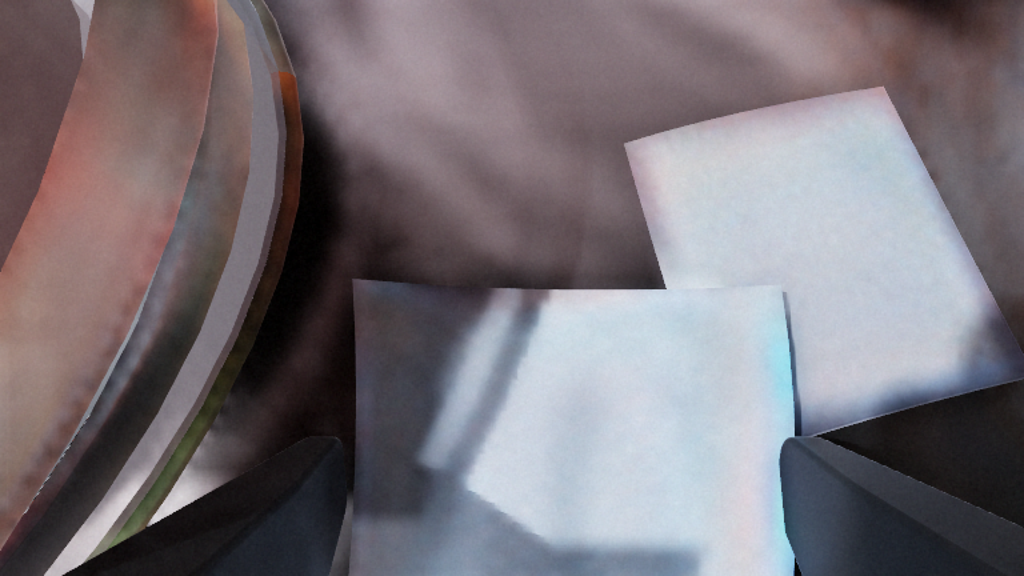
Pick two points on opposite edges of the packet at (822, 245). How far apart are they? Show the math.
True size ≈ 4.9 cm
Opposite edges: (782, 104), (872, 418)
Size in pixels = √((872 - 782)² + (418 - 104)²) = 327 px
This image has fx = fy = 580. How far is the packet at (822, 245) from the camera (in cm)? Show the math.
Depth = focal length · true size / size in pixels = 580 · 4.9 / 327 = 8.7 cm
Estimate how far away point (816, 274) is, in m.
0.083
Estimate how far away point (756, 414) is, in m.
0.076
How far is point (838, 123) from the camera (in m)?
0.091
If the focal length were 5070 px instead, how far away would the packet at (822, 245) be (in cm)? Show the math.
Depth = focal length · true size / size in pixels = 5070 · 4.9 / 327 = 76.0 cm
